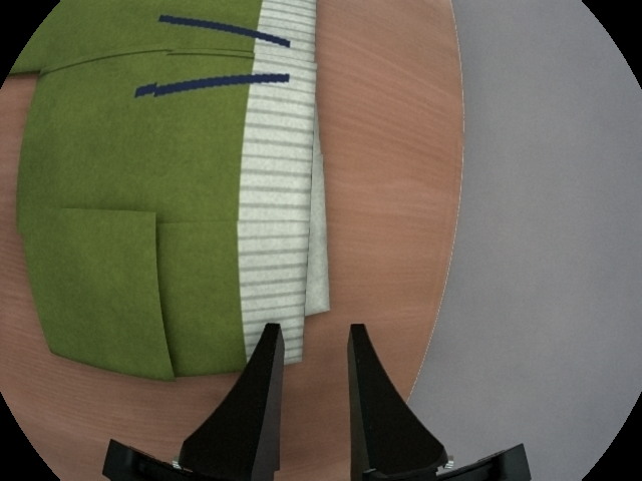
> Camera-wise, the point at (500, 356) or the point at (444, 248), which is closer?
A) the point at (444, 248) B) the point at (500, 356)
B
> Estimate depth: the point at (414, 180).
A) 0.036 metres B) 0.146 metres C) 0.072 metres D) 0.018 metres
B
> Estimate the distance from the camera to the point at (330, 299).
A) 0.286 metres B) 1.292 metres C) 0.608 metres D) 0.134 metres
D
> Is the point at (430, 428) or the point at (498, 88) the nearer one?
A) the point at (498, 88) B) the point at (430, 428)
A
